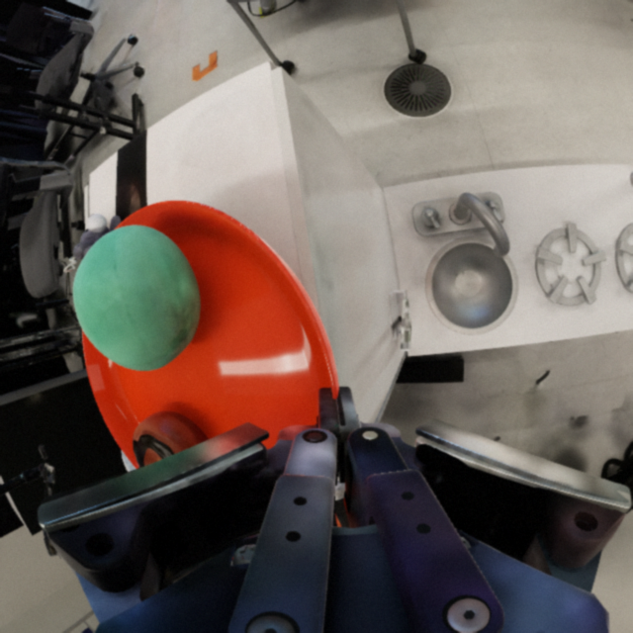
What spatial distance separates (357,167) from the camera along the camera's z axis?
0.347 meters

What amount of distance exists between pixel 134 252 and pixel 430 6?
1392 mm

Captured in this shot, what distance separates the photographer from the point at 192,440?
152 millimetres

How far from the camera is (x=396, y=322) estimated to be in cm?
43.5

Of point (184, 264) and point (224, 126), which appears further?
point (224, 126)

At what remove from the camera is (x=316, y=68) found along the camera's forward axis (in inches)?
36.92

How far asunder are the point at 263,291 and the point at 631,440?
1.383 m

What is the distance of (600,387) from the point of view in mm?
738

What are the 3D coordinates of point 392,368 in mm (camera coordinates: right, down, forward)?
(96, 66, 392)

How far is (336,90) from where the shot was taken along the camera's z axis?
3.044 ft

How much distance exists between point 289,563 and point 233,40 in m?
1.690

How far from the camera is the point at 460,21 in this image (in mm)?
707

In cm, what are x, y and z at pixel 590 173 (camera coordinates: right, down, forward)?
(47.9, -24.9, 36.6)

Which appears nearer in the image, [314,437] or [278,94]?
[314,437]

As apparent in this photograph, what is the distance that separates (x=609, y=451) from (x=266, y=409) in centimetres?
131.5

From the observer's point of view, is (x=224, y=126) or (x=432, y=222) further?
(x=432, y=222)

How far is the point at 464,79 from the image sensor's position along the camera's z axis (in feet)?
2.507
